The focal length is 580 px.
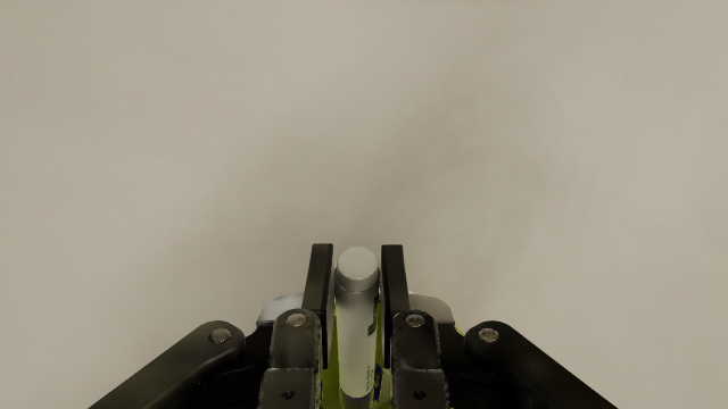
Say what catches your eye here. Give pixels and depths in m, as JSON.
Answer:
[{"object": "white marker", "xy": [355, 307], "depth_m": 0.184}]

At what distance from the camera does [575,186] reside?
32.4 cm

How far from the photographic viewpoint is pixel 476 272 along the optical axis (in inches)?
12.62

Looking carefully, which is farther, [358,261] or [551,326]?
[551,326]

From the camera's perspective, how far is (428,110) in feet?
1.07

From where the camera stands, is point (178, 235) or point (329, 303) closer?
point (329, 303)

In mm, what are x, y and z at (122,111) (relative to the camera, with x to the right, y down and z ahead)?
(-137, -52, 327)

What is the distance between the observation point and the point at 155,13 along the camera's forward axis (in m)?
0.33

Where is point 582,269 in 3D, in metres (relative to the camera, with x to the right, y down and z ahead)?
(0.122, 0.036, 0.321)

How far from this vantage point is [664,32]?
0.33m

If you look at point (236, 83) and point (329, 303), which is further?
point (236, 83)

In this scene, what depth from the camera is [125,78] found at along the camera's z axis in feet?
1.08

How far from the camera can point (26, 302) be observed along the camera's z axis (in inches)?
12.56

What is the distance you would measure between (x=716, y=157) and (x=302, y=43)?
0.24m

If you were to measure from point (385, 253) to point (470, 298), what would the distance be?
15.1cm

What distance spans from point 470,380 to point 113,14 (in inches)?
11.63

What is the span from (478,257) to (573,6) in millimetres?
155

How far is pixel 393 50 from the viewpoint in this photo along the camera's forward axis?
0.33 metres
